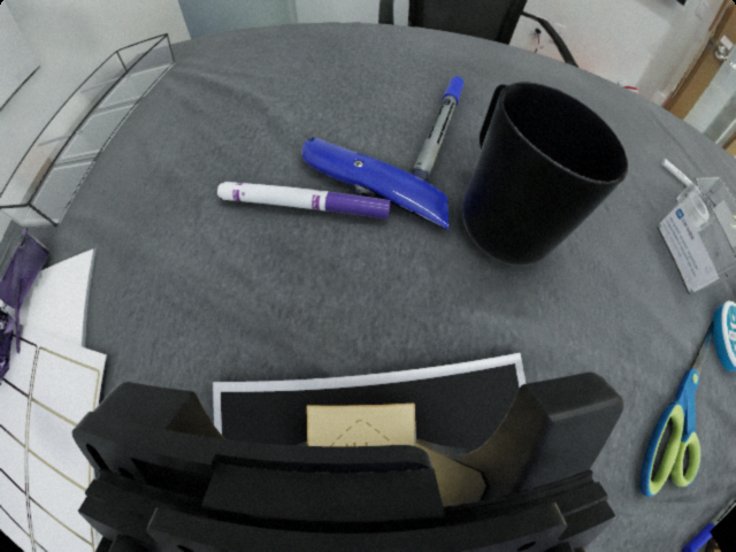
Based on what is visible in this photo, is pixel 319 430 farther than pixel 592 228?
No

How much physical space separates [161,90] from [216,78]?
0.096 m

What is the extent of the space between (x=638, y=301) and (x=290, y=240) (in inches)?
11.61

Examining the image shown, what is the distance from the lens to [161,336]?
19.0 cm

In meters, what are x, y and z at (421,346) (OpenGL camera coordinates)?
(0.033, -0.044, -0.192)

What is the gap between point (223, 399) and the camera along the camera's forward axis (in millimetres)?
164

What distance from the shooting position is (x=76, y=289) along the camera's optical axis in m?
0.200

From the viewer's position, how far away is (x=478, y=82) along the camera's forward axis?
0.318 m

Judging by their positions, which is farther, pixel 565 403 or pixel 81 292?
pixel 81 292

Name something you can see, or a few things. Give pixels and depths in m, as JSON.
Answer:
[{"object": "clear divided tray", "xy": [106, 106], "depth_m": 0.255}, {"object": "clear plastic box", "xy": [691, 224], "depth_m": 0.183}, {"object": "purple umbrella", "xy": [29, 246], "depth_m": 0.181}, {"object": "white marker", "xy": [263, 192], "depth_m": 0.222}, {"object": "black cup", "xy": [559, 142], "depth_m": 0.176}]

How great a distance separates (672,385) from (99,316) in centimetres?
49.4

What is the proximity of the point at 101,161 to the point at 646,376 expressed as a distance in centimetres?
59.8

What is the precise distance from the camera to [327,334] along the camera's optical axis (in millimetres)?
195

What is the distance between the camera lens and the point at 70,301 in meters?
0.194

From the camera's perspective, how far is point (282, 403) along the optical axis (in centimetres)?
16.5

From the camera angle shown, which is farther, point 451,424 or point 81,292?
point 81,292

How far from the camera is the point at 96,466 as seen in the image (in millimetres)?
35

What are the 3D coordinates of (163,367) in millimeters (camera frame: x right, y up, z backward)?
(-143, -64, -182)
